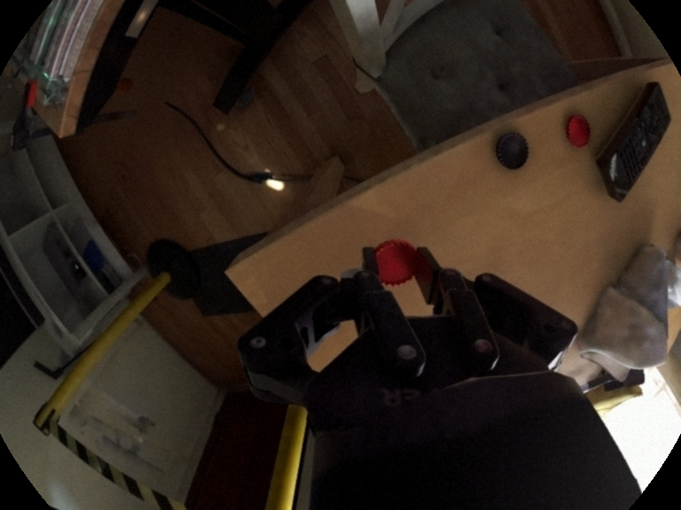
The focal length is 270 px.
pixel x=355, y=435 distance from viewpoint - 4.1 centimetres
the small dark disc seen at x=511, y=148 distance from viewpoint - 17.5 centimetres
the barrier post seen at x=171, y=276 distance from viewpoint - 113.1 centimetres
